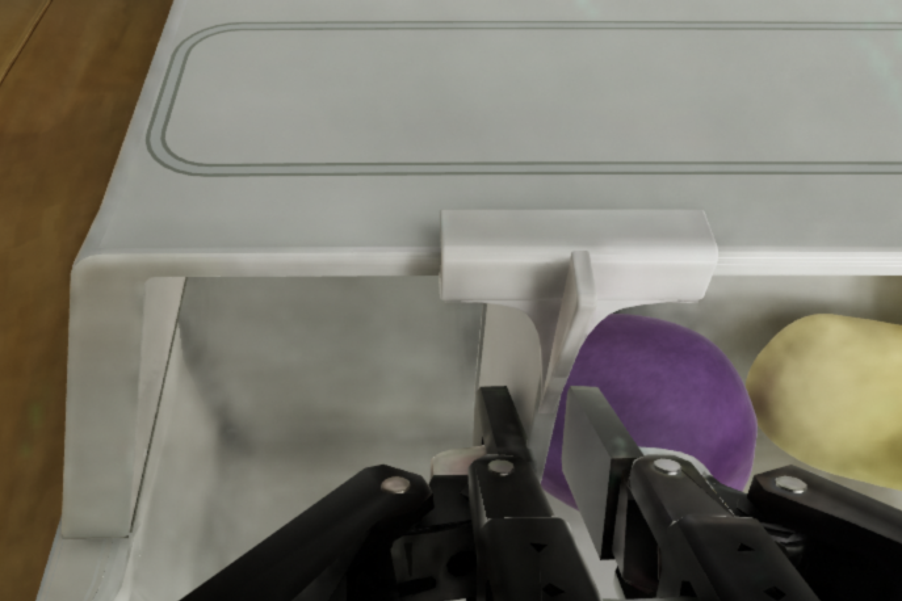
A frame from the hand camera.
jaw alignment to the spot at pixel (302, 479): 0.067 metres left; 0.068 metres down
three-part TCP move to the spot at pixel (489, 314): 0.005 metres left; 0.011 metres up; 0.050 metres forward
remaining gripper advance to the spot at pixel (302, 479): 0.095 metres
